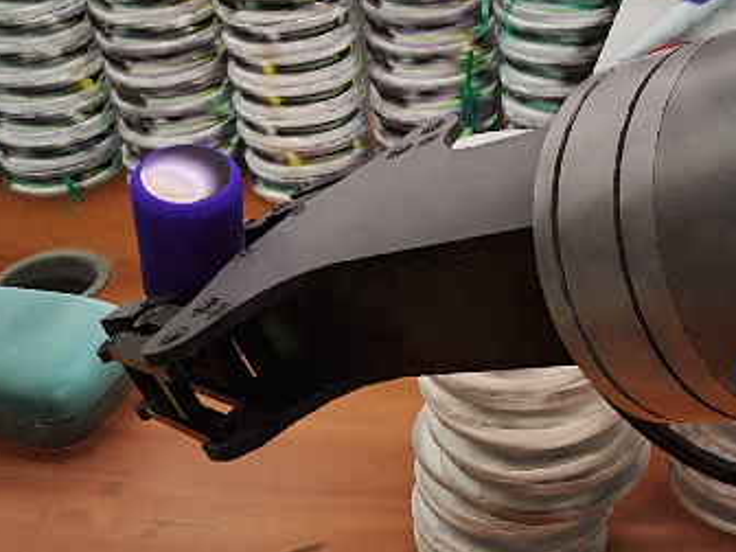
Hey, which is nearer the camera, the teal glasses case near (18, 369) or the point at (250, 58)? teal glasses case near (18, 369)
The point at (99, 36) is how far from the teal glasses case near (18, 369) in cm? 22.1
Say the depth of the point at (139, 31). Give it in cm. 64.8
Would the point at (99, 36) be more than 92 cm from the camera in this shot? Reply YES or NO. NO.
